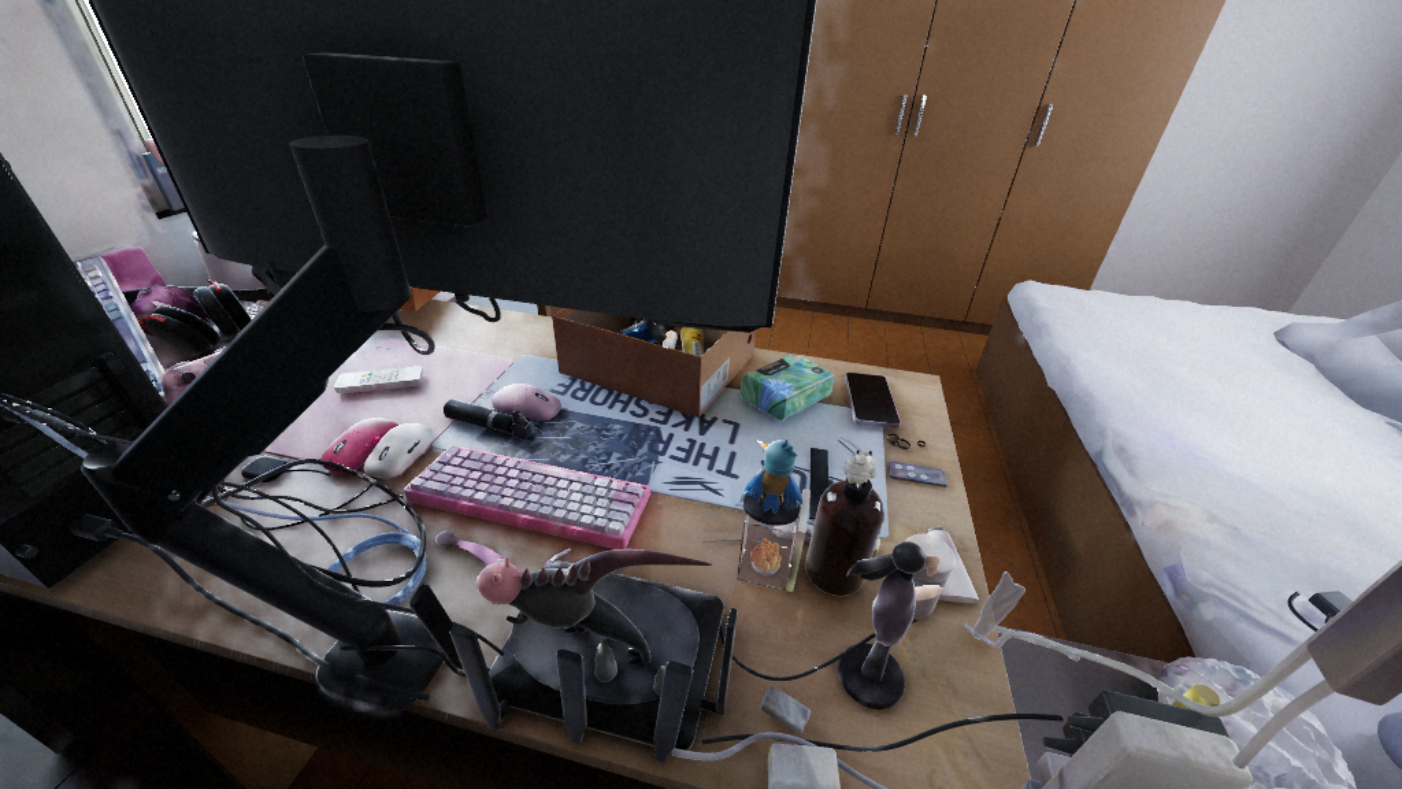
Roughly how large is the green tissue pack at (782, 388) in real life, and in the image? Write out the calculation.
Physical span: about 15.3 cm
Endpoints: (750, 403), (826, 369)
Span in pixels = sqrt((826 - 750)^2 + (403 - 369)^2) = 83 px
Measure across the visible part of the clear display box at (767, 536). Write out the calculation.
Physical span: about 6.9 cm
Endpoints: (742, 533), (803, 541)
Span in pixels = sqrt((803 - 742)^2 + (541 - 533)^2) = 62 px
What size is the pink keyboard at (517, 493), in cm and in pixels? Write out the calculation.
Physical span: about 31.6 cm
Endpoints: (420, 473), (639, 518)
Span in pixels = sqrt((639 - 420)^2 + (518 - 473)^2) = 224 px
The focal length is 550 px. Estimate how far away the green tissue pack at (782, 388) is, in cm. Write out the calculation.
Depth = focal length * physical span / span in pixels = 550 * 15.3 / 83 = 101.4 cm
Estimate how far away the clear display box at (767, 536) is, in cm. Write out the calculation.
Depth = focal length * physical span / span in pixels = 550 * 6.9 / 62 = 61.2 cm
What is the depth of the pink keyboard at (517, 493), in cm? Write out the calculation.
Depth = focal length * physical span / span in pixels = 550 * 31.6 / 224 = 77.6 cm
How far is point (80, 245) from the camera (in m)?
1.056
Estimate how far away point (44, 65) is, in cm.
97.3
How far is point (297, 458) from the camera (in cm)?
81.6
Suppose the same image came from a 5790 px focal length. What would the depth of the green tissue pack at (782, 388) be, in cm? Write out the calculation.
Depth = focal length * physical span / span in pixels = 5790 * 15.3 / 83 = 1067.3 cm
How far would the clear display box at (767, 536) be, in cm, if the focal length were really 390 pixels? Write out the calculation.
Depth = focal length * physical span / span in pixels = 390 * 6.9 / 62 = 43.4 cm
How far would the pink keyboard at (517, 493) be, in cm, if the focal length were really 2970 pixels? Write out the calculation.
Depth = focal length * physical span / span in pixels = 2970 * 31.6 / 224 = 419.0 cm
